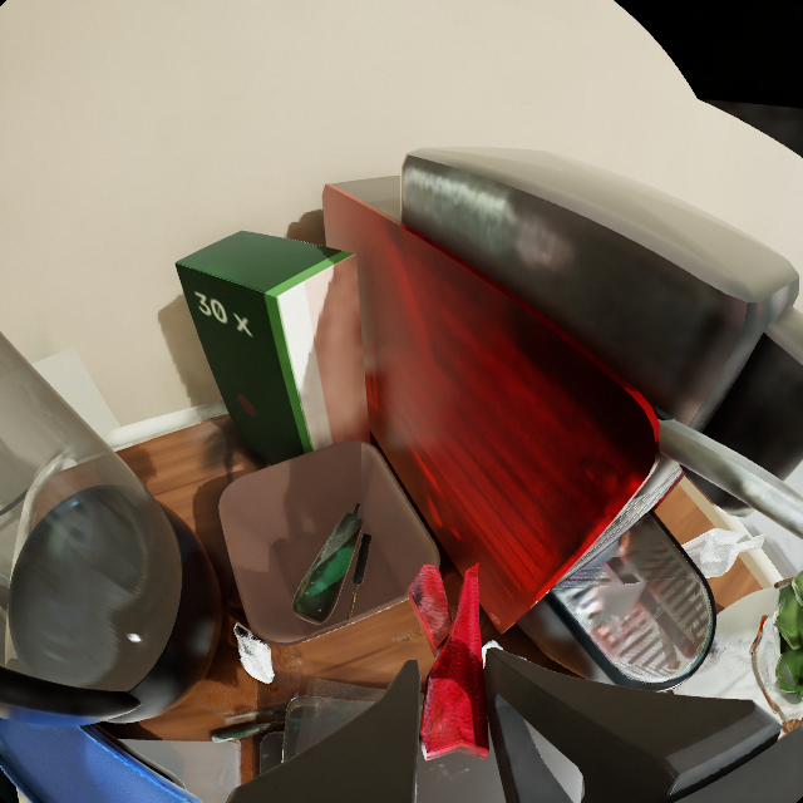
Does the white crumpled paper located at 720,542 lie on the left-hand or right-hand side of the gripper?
Right.
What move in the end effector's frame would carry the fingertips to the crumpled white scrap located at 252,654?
Left by 98 mm, down by 65 mm and forward by 91 mm.
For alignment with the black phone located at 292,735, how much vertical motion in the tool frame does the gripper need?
Down by 84 mm.
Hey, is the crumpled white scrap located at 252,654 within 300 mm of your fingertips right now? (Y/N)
Y.
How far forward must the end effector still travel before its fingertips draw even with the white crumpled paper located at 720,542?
Approximately 77 mm.
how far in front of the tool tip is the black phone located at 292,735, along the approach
Approximately 47 mm.
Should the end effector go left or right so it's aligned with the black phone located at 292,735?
Left.
